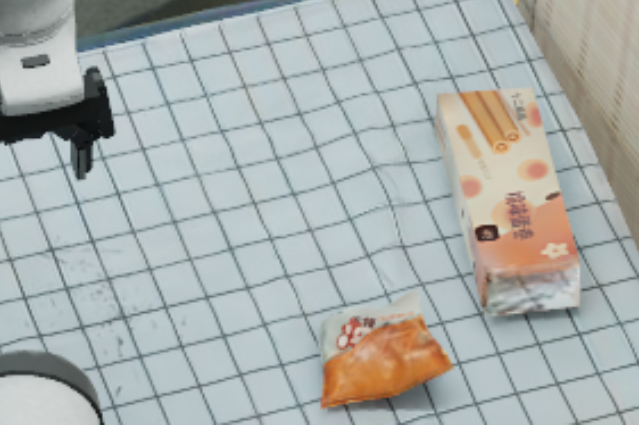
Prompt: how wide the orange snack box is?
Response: 0.09 m

